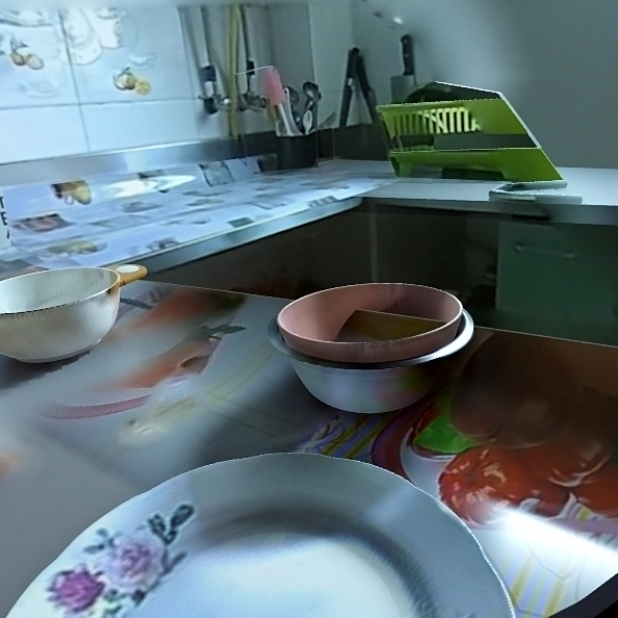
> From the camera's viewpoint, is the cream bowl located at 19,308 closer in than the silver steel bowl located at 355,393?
no
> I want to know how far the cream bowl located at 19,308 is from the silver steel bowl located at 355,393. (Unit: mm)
321
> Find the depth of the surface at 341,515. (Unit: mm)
224
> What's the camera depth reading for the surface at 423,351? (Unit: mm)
277
